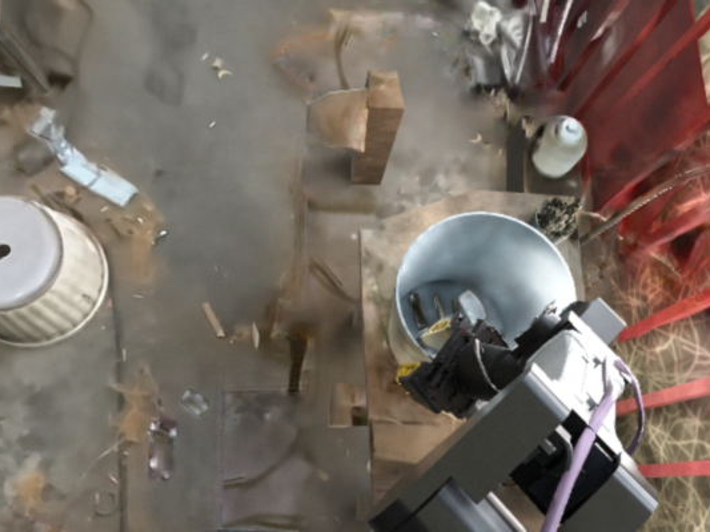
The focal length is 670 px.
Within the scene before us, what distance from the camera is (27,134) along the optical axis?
1.450 m

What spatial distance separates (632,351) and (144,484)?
965mm

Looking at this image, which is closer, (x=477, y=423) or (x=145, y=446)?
(x=477, y=423)

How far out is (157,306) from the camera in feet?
4.562

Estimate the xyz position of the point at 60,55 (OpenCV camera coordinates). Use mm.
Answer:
(-660, -474, 1509)

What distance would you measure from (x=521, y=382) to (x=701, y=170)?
2.758 ft

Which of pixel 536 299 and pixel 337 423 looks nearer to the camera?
pixel 536 299

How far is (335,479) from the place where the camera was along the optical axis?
1327mm

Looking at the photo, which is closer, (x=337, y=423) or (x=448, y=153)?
(x=337, y=423)

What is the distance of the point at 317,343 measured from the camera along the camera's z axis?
4.606 ft

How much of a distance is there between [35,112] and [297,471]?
0.951m

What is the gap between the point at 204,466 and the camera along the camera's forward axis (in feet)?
4.293

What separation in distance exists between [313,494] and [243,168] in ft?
2.322

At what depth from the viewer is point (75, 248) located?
1.273m

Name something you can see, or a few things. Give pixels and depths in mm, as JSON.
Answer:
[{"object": "pale blue wrapper strip", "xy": [47, 127], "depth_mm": 1452}, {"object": "cream upturned ribbed plant pot", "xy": [11, 297], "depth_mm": 1203}, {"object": "small white bottle", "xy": [560, 136], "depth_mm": 1350}]

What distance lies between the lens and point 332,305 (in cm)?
143.0

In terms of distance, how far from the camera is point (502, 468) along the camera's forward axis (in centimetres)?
34.1

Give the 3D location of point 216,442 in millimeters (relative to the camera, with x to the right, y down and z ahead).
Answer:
(-273, 347, 1325)
